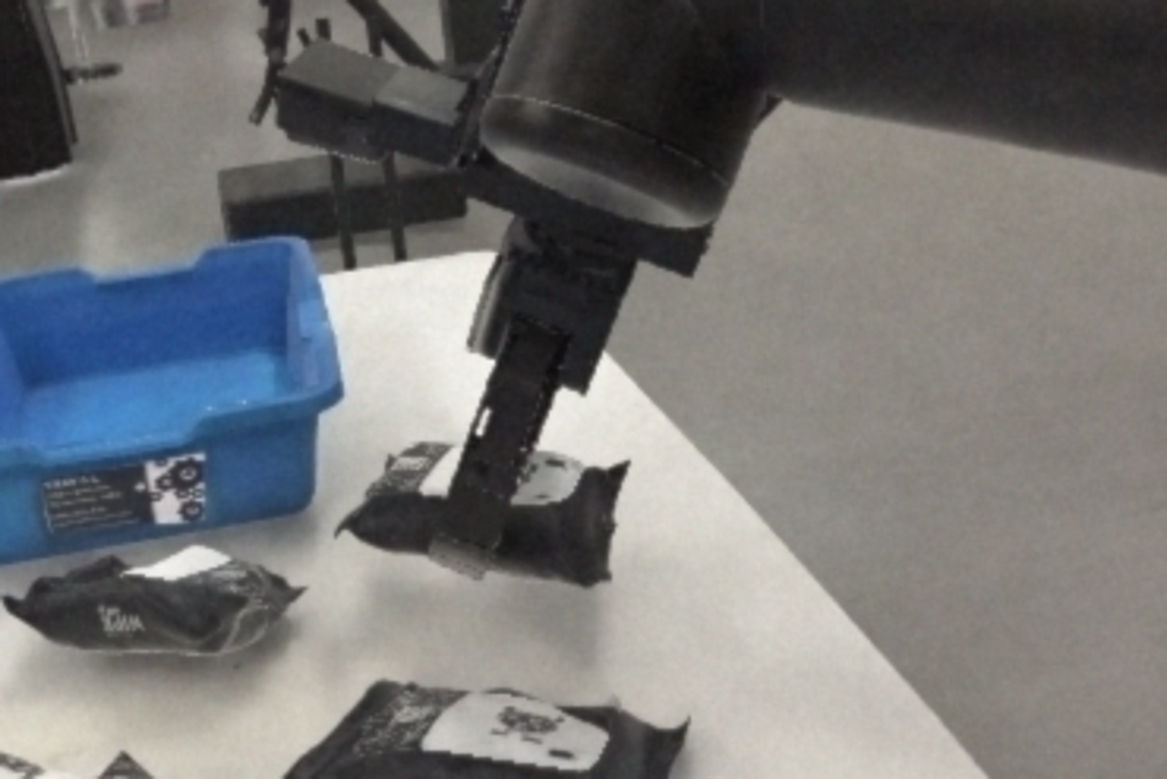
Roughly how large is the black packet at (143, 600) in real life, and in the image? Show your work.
Physical span: about 13.0 cm
Edges: (3, 600), (296, 600)
Apparent span = 296 - 3 = 293 px
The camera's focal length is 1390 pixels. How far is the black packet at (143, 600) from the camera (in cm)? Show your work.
Depth = focal length * physical span / apparent span = 1390 * 13.0 / 293 = 61.7 cm
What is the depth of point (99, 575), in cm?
65.8
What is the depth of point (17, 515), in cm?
71.9
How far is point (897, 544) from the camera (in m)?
2.12
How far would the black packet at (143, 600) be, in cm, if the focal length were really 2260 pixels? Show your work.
Depth = focal length * physical span / apparent span = 2260 * 13.0 / 293 = 100.3 cm
